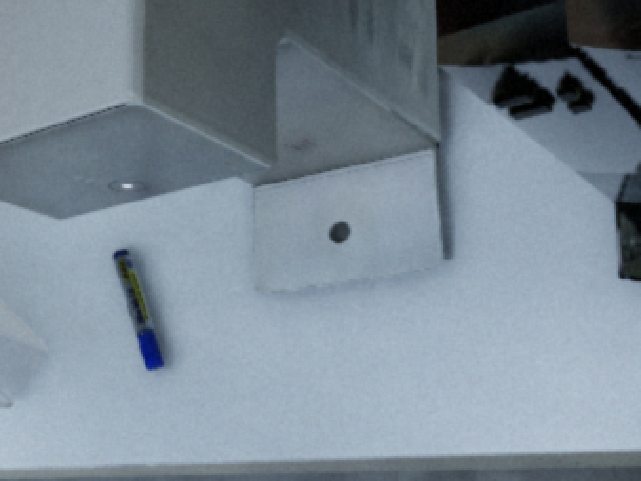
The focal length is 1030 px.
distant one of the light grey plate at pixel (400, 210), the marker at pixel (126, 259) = marker
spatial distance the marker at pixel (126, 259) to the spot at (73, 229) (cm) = 10.0
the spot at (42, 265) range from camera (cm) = 107.4
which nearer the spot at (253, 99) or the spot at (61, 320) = spot at (253, 99)
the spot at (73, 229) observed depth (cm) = 106.1
